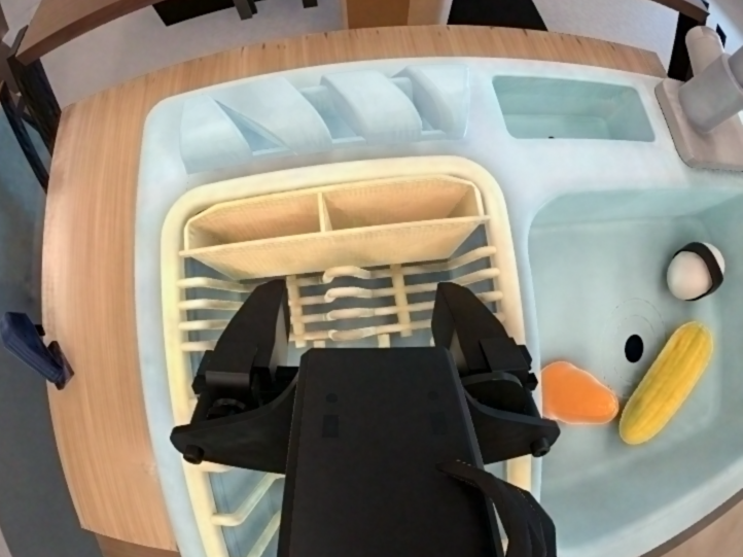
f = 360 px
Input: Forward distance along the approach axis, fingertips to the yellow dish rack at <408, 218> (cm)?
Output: 3.5 cm.
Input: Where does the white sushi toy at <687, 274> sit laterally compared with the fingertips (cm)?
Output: Right by 20.0 cm.
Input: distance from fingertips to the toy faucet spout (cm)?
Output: 20.4 cm.
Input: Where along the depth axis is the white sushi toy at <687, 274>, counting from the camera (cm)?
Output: 15.2 cm.
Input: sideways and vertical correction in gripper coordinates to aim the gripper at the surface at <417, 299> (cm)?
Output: Right by 3.0 cm, down by 2.5 cm.
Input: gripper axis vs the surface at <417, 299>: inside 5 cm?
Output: Yes.
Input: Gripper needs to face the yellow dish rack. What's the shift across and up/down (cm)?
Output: Right by 2.1 cm, up by 1.9 cm.
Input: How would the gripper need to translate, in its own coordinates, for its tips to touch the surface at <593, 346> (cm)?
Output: Right by 13.8 cm, down by 4.8 cm, forward by 1.8 cm.
